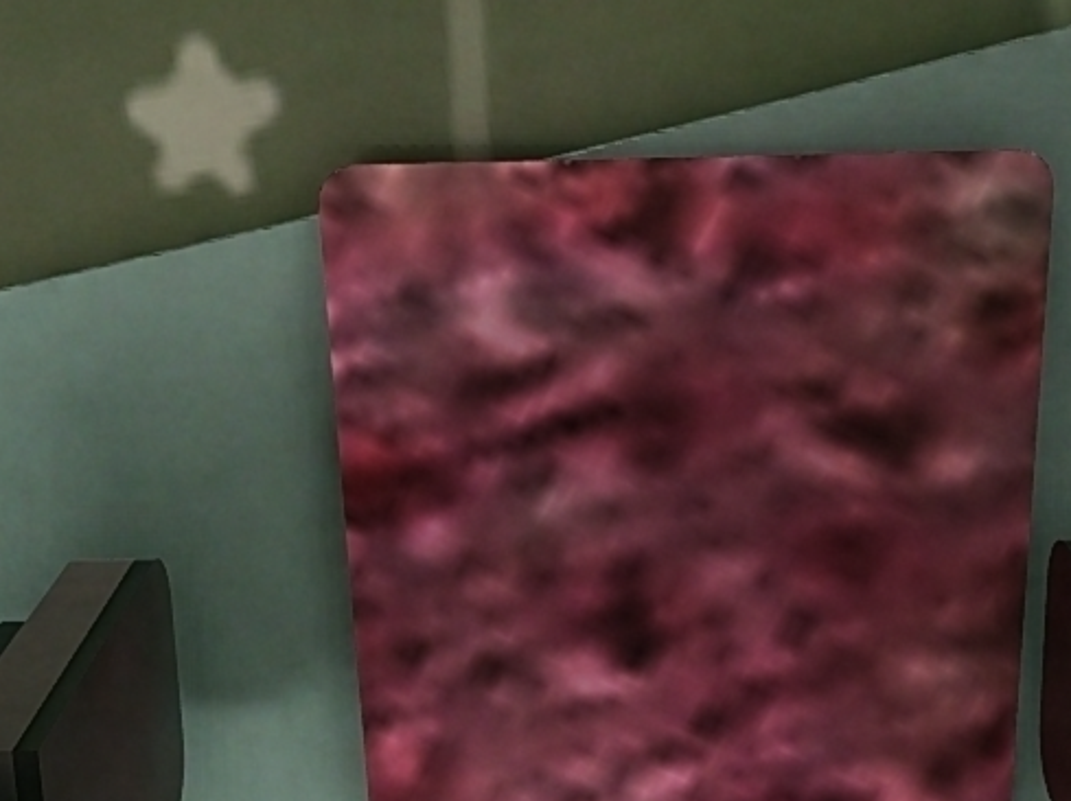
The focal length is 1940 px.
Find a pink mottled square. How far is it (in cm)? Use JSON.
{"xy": [653, 747], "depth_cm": 16.9}
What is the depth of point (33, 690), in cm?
12.7
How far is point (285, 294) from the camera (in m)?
0.160
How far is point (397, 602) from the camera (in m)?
0.165
